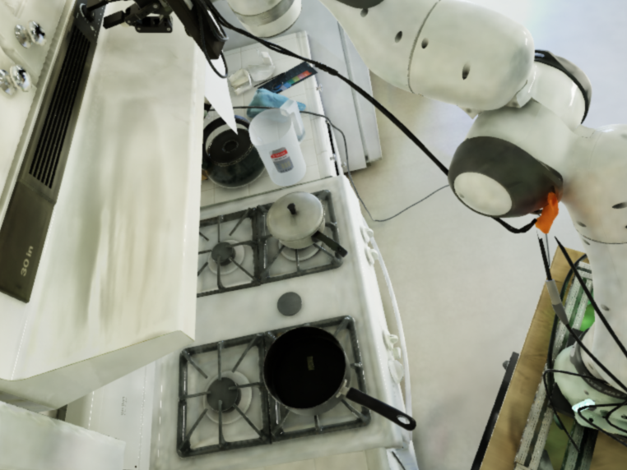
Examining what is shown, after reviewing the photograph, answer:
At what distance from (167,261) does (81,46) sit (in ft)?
1.287

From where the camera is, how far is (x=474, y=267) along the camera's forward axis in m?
2.154

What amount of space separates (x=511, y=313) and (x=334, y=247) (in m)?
1.181

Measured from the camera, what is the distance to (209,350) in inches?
47.65

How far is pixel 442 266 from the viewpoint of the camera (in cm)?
218.9

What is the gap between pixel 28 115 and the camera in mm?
587

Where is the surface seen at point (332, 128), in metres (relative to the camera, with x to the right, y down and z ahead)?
(0.088, -0.510, 2.243)

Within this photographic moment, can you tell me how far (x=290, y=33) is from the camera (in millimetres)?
1846

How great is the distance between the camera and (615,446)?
889 millimetres

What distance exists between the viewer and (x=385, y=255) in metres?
2.279

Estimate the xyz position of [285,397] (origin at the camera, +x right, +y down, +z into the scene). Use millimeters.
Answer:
(-63, 371, 1071)

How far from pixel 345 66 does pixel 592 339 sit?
1561mm

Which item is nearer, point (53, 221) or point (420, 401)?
point (53, 221)

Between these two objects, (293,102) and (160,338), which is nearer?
(160,338)

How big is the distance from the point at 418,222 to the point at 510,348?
2.401 ft

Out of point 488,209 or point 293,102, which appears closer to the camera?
point 488,209

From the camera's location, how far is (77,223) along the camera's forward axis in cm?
57.3
